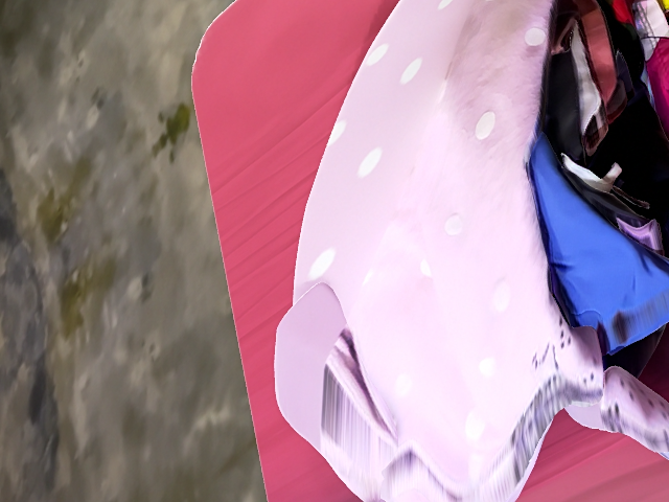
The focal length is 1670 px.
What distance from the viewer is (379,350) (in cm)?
101.9

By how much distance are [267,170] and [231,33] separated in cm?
13.7

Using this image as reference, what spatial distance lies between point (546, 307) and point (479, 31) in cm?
18.3

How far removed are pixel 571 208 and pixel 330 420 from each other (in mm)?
239

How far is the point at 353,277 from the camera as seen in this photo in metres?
1.064

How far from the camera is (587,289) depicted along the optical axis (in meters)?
0.916

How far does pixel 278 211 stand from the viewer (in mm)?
1291

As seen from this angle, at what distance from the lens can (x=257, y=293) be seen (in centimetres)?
129.5

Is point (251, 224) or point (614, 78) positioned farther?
point (251, 224)

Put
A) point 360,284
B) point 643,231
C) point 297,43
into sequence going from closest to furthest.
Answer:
point 643,231
point 360,284
point 297,43

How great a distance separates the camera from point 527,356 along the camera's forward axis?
37.19 inches

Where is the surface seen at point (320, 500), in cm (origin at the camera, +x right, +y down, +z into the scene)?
(-1.0, 18.0, 120.2)

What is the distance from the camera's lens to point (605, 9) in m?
1.027

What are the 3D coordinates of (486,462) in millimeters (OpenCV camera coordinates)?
(90, 126, 993)

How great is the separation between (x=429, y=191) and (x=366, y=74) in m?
0.149

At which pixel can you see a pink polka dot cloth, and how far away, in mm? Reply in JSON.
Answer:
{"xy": [405, 192], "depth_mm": 1041}

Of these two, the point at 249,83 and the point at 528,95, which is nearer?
the point at 528,95

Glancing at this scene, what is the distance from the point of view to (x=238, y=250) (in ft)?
4.337
